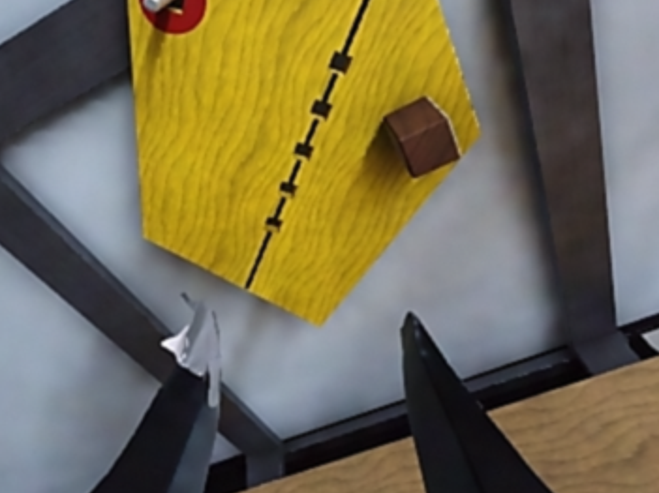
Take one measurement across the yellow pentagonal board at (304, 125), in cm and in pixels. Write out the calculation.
Actual size ≈ 14.0 cm
Edges: (139, 158), (467, 93)
Size in the image = √((467 - 139)² + (158 - 93)²) = 334 px
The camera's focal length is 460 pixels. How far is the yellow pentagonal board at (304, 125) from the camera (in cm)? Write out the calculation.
Depth = focal length × actual size / size in the image = 460 × 14.0 / 334 = 19.3 cm
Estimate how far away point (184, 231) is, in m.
0.220
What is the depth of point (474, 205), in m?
0.255
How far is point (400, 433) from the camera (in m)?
0.352
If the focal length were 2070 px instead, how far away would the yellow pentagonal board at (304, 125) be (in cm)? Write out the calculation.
Depth = focal length × actual size / size in the image = 2070 × 14.0 / 334 = 86.8 cm
